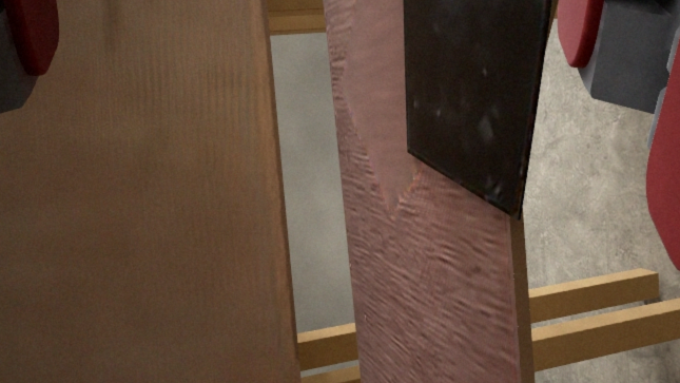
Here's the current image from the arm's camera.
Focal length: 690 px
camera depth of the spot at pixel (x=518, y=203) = 206 millimetres
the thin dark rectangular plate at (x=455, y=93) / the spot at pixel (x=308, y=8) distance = 613 millimetres
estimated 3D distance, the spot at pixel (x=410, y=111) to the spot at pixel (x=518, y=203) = 78 millimetres
